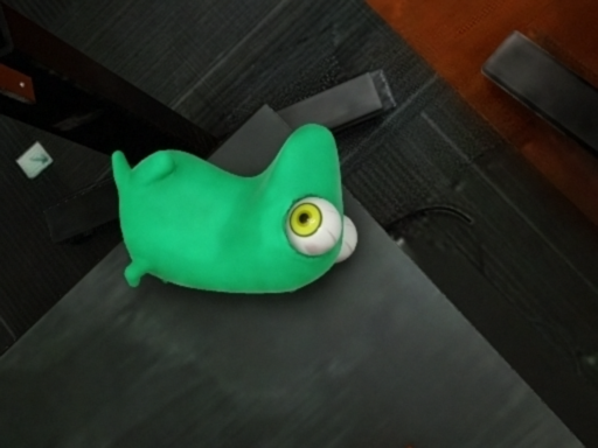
Find the depth of the green toy near (217,221). Say it as you would aloud. Answer: Three hundred thirty-nine millimetres.
Find the depth of the spot at (148,342). Say it as you would aloud. Answer: Three hundred ninety-seven millimetres.
Find the depth of the spot at (254,275). Say it as you would aloud. Answer: Three hundred thirty-three millimetres.
Find the depth of the spot at (543,420). Say it as you would aloud. Answer: Three hundred forty-six millimetres.
Find the depth of the spot at (133,363). Say it as you would aloud. Answer: Three hundred ninety-eight millimetres.
Find the depth of the spot at (588,268). Say it as you would aloud. Answer: One thousand thirty-six millimetres.
which is deeper the spot at (403,41) or the spot at (322,233) Answer: The spot at (403,41).
